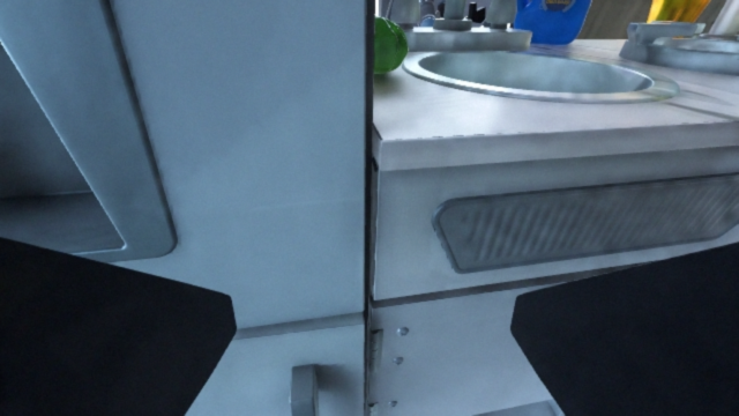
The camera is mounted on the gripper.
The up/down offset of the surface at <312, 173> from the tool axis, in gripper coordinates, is 30 mm up.
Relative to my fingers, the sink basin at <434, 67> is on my right.
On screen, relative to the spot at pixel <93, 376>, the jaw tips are higher.
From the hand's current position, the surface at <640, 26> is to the right.
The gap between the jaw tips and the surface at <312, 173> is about 49 mm.
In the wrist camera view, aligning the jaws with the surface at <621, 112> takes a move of 107 mm to the right and 49 mm up.
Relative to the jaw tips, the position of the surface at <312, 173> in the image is higher.
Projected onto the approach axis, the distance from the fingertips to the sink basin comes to 207 mm.
